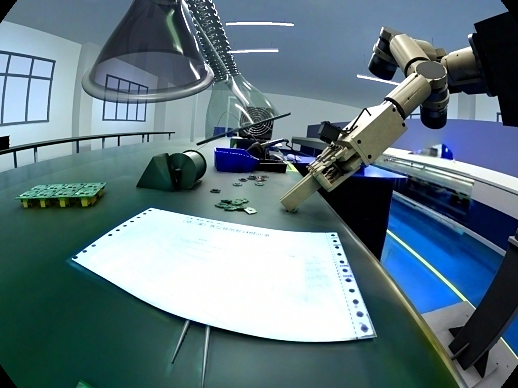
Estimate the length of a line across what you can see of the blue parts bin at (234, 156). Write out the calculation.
Physical size ≈ 12.0 cm
Edges: (214, 159), (258, 162)
Apparent size = sqrt((258 - 214)^2 + (162 - 159)^2) = 44 px
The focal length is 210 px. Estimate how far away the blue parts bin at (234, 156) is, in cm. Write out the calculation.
Distance from the camera = focal length * physical size / apparent size = 210 * 12.0 / 44 = 57.3 cm
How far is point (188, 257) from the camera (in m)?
0.163
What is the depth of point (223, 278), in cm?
14.0
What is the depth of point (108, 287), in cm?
11.2
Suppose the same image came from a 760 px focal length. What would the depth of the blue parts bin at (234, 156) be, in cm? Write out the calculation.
Distance from the camera = focal length * physical size / apparent size = 760 * 12.0 / 44 = 207.3 cm
